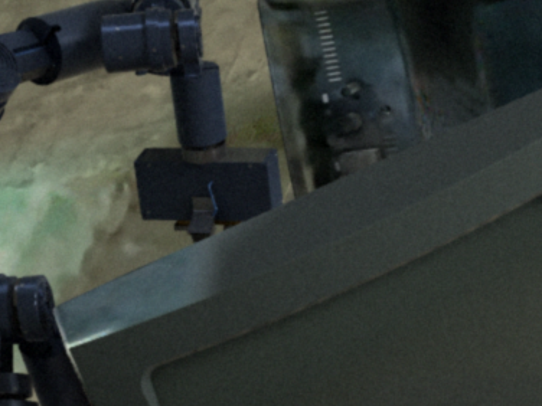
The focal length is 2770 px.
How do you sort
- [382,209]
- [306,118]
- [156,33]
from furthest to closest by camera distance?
[306,118] → [156,33] → [382,209]

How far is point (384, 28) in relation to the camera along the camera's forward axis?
3256mm

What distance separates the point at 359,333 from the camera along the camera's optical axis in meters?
2.547

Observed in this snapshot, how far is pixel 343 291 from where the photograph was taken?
252.6cm

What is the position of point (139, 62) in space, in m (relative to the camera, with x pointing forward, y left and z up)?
(3.096, 0.147, 0.157)

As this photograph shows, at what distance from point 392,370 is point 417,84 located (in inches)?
30.45

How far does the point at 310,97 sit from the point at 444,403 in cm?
78.2

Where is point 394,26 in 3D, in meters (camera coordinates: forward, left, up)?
(3.251, -0.144, 0.207)

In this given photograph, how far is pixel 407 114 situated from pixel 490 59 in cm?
20.5

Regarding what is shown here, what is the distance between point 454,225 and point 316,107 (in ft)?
2.644

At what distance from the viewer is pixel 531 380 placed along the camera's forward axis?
8.558ft

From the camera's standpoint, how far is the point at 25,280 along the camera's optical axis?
2620 mm

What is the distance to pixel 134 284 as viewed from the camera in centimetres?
255.4

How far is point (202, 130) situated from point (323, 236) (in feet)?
2.119

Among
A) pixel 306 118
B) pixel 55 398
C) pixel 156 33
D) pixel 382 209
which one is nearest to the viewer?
pixel 382 209

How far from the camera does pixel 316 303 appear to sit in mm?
2524

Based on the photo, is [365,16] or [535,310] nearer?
[535,310]

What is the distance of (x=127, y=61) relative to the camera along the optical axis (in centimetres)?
309.4

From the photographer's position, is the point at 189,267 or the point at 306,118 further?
the point at 306,118

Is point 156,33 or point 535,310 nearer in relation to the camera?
point 535,310

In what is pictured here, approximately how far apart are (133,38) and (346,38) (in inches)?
12.18

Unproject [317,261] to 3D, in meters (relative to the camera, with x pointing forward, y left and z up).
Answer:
(2.496, -0.042, -0.053)

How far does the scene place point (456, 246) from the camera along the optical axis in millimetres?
2539
